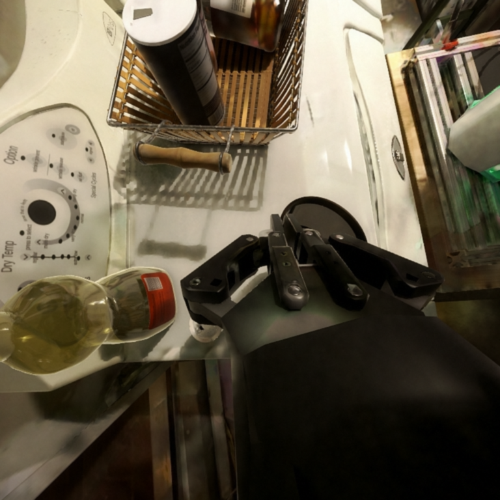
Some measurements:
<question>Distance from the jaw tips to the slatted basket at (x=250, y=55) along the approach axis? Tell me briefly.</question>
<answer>0.330 m from the fingertips.</answer>
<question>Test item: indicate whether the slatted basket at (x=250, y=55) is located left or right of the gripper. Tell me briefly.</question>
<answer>Easy: left.</answer>
